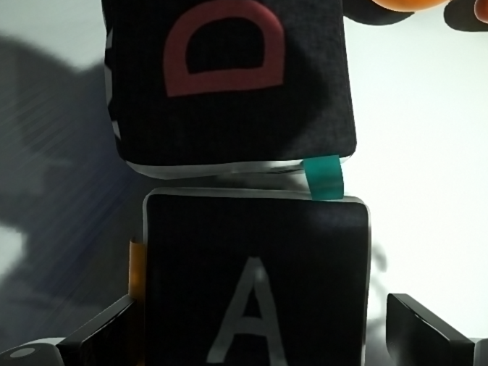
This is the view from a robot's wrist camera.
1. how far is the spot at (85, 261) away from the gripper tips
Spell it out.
one hundred twenty-six millimetres
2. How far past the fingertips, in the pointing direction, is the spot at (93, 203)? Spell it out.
fifty-eight millimetres
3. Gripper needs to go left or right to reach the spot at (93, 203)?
left
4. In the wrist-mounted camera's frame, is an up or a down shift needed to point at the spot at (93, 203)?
up
